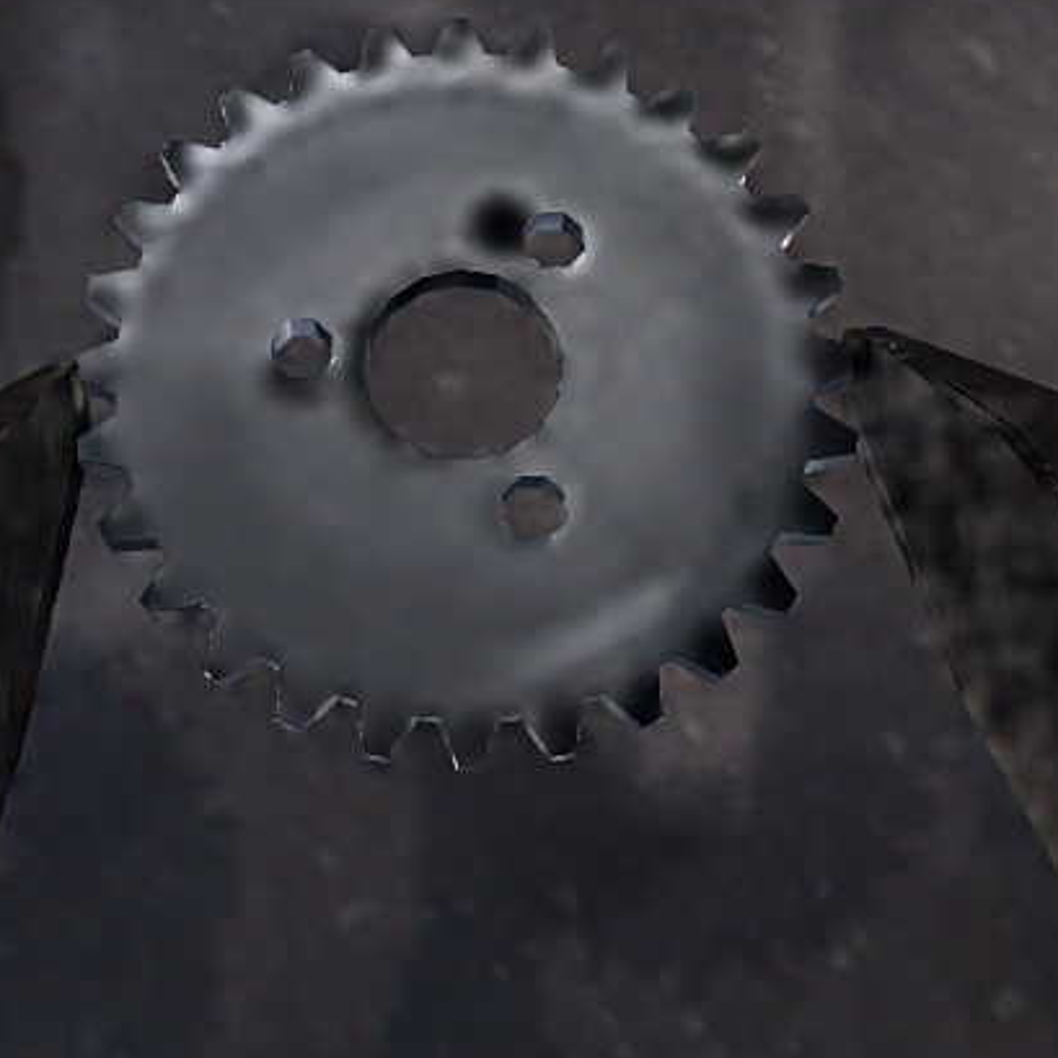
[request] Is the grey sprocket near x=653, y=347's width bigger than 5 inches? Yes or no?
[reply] No.
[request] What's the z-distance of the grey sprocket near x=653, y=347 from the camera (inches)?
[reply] ~5.1 inches.
